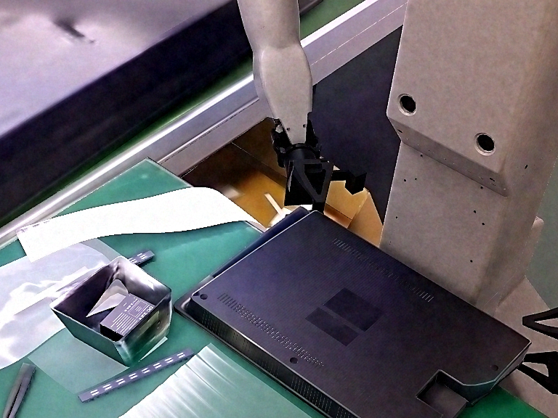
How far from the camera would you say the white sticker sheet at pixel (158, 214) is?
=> Somewhere near 4.8 ft.
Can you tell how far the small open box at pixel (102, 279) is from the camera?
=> That's 4.2 ft.
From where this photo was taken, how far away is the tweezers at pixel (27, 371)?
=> The camera is 4.0 ft from the tweezers at pixel (27, 371).
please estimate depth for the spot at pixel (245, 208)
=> Roughly 6.8 ft.
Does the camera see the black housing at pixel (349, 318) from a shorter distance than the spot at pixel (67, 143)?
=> yes
